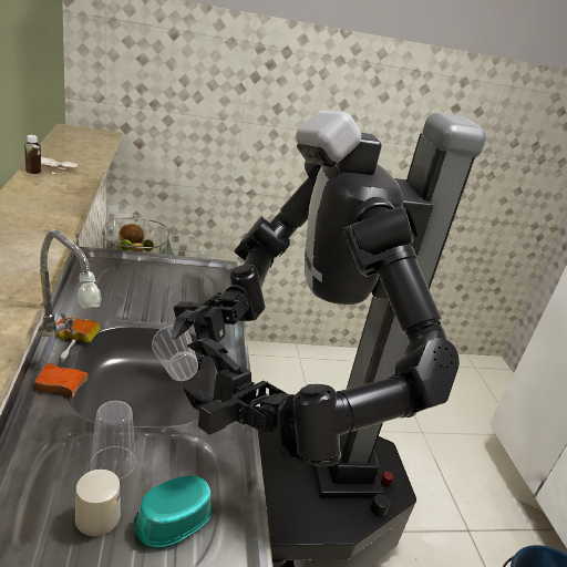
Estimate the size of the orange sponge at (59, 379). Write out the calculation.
Actual size ≈ 9.8 cm
Edges: (37, 375), (81, 384)
Size in the image = √((81 − 37)² + (384 − 375)²) = 45 px
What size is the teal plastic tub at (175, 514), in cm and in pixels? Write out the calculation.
Actual size ≈ 14.3 cm
Edges: (135, 530), (210, 493)
Size in the image = √((210 − 135)² + (530 − 493)²) = 84 px
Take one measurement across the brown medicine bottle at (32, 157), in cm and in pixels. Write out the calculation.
Actual size ≈ 9.7 cm
Edges: (32, 142), (33, 173)
Size in the image = √((33 − 32)² + (173 − 142)²) = 31 px
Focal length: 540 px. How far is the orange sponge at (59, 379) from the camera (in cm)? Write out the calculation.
Depth = focal length × actual size ÷ size in the image = 540 × 9.8 ÷ 45 = 117.6 cm
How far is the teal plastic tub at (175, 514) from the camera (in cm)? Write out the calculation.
Depth = focal length × actual size ÷ size in the image = 540 × 14.3 ÷ 84 = 91.9 cm
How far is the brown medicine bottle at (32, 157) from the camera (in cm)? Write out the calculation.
Depth = focal length × actual size ÷ size in the image = 540 × 9.7 ÷ 31 = 169.0 cm
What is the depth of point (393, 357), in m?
1.577
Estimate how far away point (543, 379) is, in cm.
211.9
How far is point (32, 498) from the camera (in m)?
0.999
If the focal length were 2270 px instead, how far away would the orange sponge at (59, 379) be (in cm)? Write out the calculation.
Depth = focal length × actual size ÷ size in the image = 2270 × 9.8 ÷ 45 = 494.4 cm
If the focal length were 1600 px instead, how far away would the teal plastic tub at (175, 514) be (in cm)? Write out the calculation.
Depth = focal length × actual size ÷ size in the image = 1600 × 14.3 ÷ 84 = 272.4 cm
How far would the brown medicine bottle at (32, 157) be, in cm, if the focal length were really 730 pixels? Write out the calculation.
Depth = focal length × actual size ÷ size in the image = 730 × 9.7 ÷ 31 = 228.4 cm
